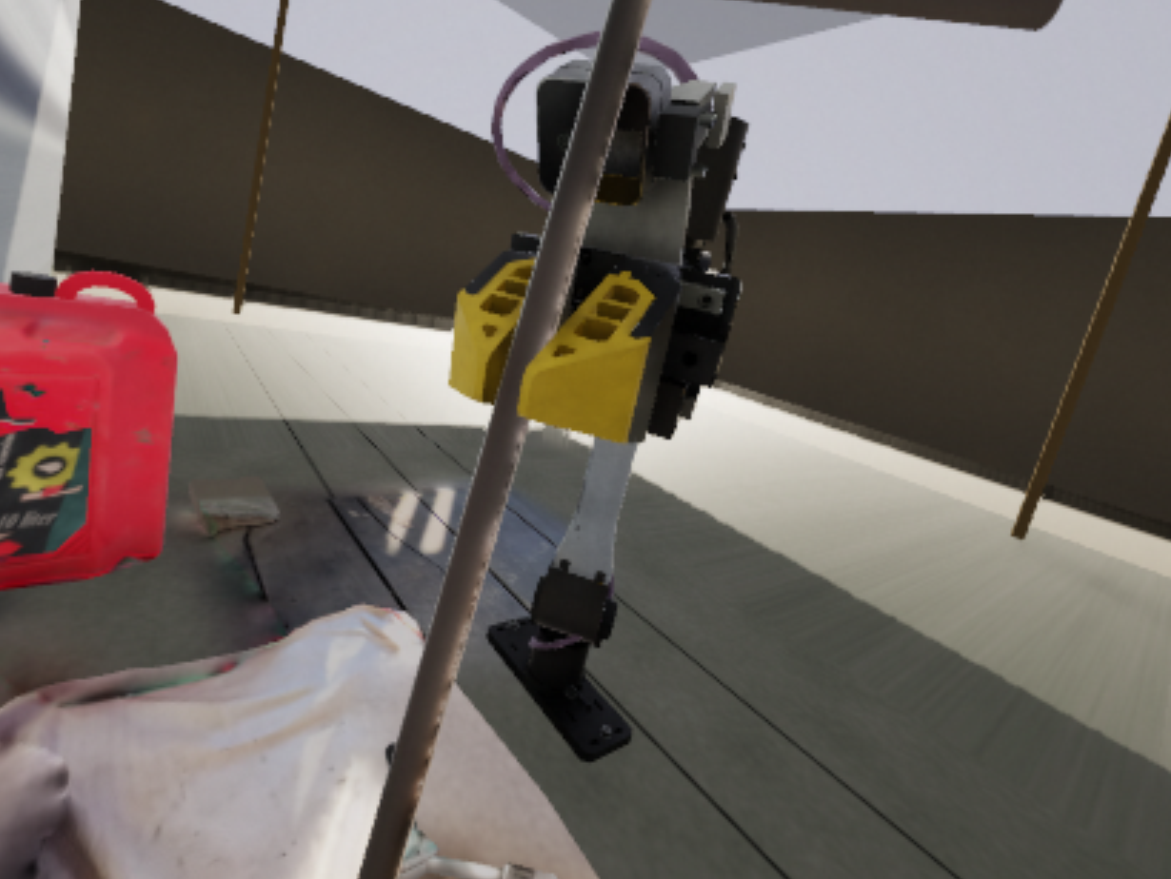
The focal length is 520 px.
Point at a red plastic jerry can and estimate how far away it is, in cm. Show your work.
Location: (9, 503)
Opposite edges: (54, 291), (54, 585)
Span in pixels = 585 - 291 = 294 px
Actual span ≈ 32.5 cm
Depth = focal length * actual span / span in pixels = 520 * 32.5 / 294 = 57.5 cm
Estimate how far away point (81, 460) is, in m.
0.569
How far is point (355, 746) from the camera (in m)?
0.469
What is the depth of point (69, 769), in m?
0.397
